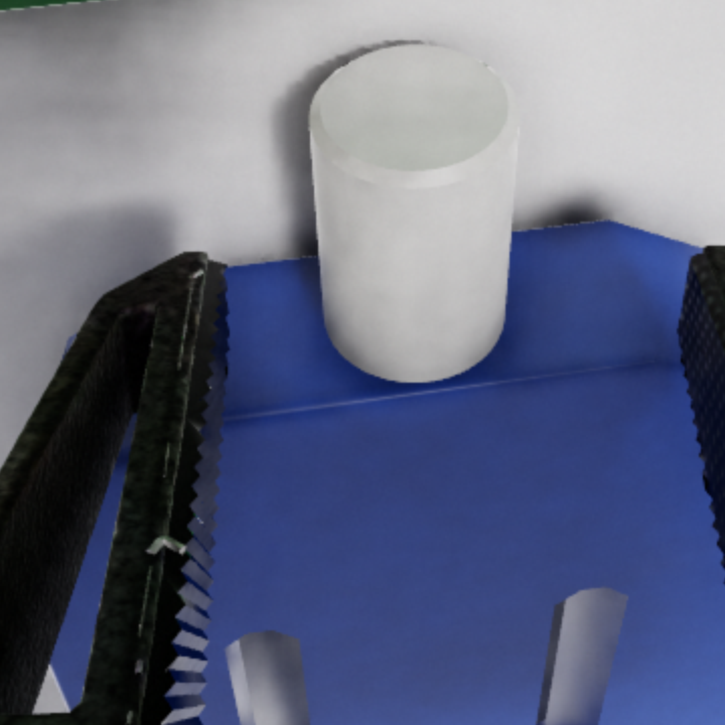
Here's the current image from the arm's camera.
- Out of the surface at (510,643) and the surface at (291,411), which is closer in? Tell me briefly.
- Pretty sure it's the surface at (291,411).
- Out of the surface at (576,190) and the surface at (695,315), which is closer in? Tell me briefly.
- Pretty sure it's the surface at (695,315).
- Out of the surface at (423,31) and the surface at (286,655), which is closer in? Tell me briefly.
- Pretty sure it's the surface at (423,31).
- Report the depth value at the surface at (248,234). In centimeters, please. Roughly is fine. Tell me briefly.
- Roughly 15 cm from the viewpoint.
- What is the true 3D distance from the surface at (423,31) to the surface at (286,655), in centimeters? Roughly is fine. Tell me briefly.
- That's roughly 12 cm.
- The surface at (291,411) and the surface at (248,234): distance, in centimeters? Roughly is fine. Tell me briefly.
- 2 cm or so.
